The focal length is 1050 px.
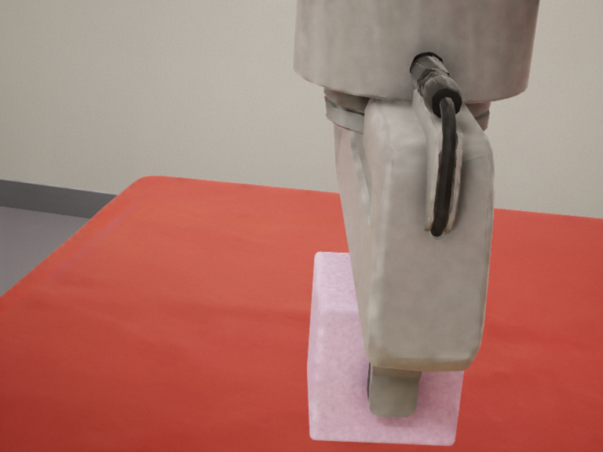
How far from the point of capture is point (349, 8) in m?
0.350

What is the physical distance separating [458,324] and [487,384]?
0.284 m

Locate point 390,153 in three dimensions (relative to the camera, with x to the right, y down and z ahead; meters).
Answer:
(0.027, -0.022, 0.313)

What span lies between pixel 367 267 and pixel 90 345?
0.312m

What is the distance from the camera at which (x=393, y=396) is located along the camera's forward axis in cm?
39.2

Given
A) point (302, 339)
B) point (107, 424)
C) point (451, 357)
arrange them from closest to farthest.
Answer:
point (451, 357) < point (107, 424) < point (302, 339)

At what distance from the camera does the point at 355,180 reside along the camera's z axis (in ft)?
1.312

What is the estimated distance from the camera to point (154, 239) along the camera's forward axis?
0.763 m

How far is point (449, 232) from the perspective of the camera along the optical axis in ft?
1.025

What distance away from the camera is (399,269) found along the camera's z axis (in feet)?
1.031

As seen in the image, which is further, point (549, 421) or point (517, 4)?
point (549, 421)

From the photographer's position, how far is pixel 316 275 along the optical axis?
0.427 meters

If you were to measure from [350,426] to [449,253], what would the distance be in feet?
0.406

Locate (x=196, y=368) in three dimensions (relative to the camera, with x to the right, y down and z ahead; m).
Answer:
(-0.059, 0.080, 0.588)

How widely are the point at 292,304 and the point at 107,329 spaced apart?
12.1cm

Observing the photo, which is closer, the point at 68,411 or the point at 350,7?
the point at 350,7

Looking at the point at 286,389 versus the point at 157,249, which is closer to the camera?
the point at 286,389

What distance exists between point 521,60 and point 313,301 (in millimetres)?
134

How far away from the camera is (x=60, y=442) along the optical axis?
51.0 centimetres

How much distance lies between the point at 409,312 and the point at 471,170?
0.154 ft

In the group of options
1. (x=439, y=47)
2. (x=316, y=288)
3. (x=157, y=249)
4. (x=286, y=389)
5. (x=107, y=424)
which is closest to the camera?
(x=439, y=47)

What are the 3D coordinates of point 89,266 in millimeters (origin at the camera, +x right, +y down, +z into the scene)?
(-145, 28, 711)

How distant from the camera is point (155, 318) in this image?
0.644 meters
